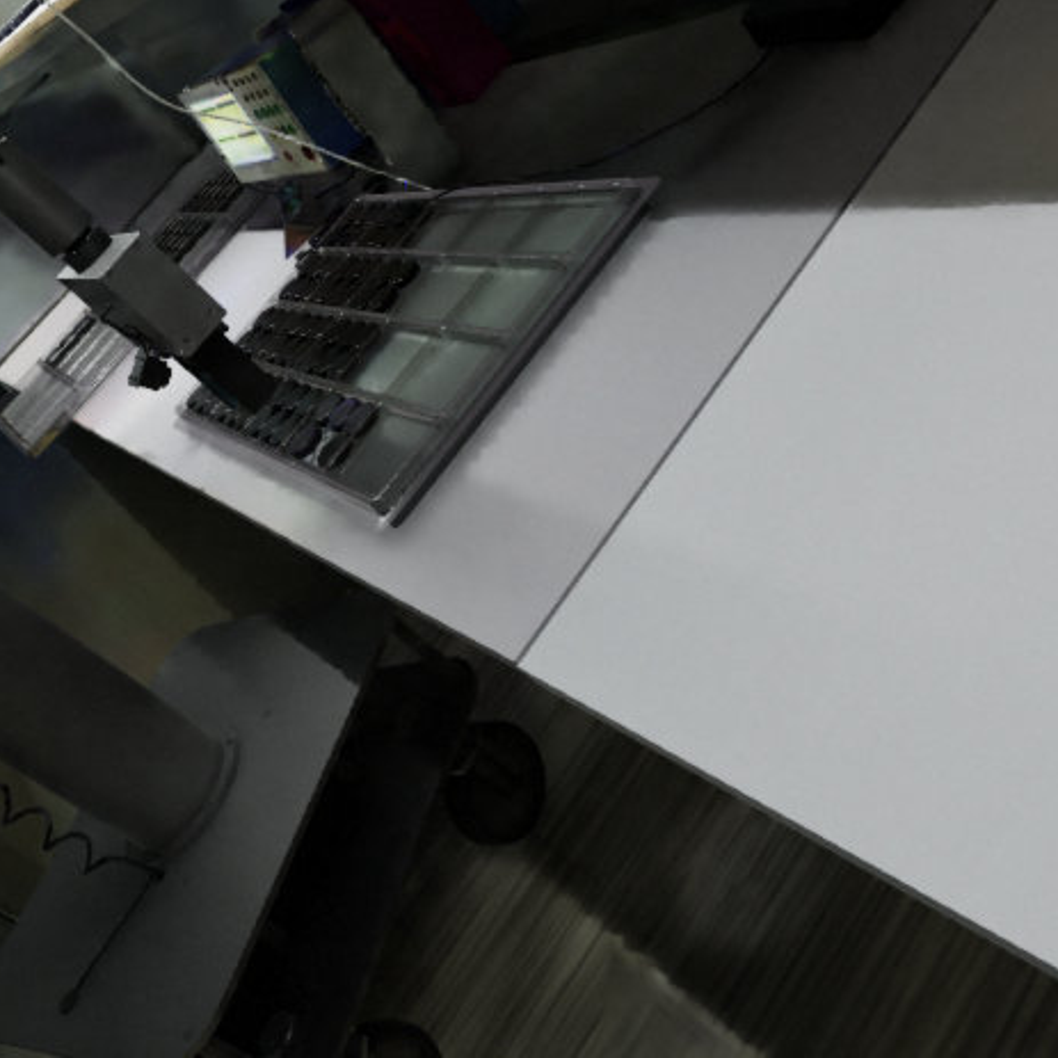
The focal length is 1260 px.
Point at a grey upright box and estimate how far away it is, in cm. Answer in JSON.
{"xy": [405, 113], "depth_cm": 119.7}
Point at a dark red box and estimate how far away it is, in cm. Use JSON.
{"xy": [410, 23], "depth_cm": 131.8}
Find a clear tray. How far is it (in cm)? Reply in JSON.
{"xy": [476, 330], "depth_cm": 89.4}
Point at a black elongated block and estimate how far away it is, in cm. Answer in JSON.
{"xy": [803, 17], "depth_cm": 88.5}
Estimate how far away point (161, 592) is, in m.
2.384
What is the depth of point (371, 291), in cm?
110.1
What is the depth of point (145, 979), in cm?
138.5
